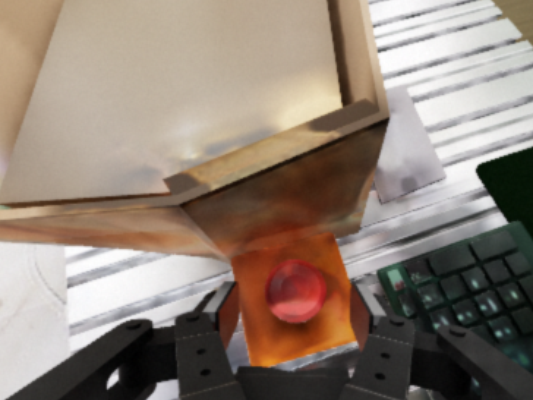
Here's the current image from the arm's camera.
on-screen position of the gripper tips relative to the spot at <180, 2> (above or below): below
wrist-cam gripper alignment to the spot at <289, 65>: 0.1 inches left and 4.9 inches up
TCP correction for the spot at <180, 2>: 2.8 inches left and 6.7 inches up
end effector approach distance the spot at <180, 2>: 2.3 inches
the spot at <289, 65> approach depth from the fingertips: 1.3 inches
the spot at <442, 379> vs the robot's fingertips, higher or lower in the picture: lower
